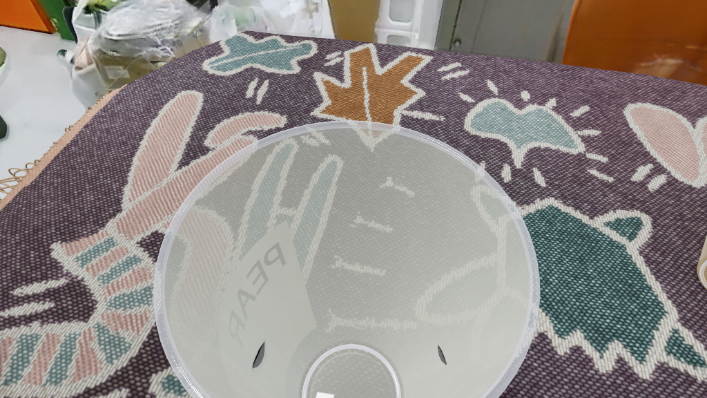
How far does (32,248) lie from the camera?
0.914ft

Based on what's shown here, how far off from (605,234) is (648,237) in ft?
0.103

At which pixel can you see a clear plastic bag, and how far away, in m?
(123,42), 1.046 m

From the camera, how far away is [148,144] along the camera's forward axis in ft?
1.146

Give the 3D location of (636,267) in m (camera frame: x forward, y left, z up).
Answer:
(0.273, -0.200, -0.049)

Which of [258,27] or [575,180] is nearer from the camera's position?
[575,180]

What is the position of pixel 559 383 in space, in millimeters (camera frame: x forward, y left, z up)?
(225, -120, -107)

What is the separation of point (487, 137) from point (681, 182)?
16.0cm

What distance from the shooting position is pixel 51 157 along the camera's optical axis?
0.342m

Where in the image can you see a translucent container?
(303, 253)

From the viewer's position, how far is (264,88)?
0.402 m

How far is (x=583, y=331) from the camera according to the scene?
0.801 ft

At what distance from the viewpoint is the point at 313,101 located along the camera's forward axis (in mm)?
389

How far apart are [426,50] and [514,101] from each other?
0.126 m

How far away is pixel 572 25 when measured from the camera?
54.0 centimetres

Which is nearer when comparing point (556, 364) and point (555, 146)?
point (556, 364)

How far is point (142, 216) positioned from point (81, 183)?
0.070 m

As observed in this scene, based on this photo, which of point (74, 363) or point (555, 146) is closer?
point (74, 363)

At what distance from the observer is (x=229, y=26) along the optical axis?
1.429m
